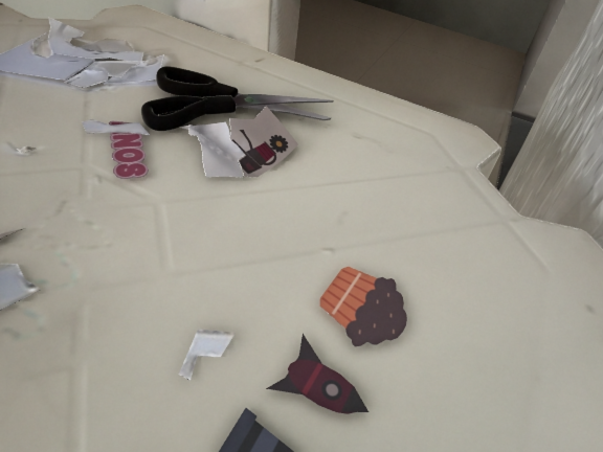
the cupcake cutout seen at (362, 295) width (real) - 4.9 cm
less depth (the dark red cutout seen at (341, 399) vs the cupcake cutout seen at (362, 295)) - the dark red cutout
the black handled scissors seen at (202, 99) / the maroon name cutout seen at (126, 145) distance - 7.2 cm
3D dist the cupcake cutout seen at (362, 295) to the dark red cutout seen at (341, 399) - 6.0 cm
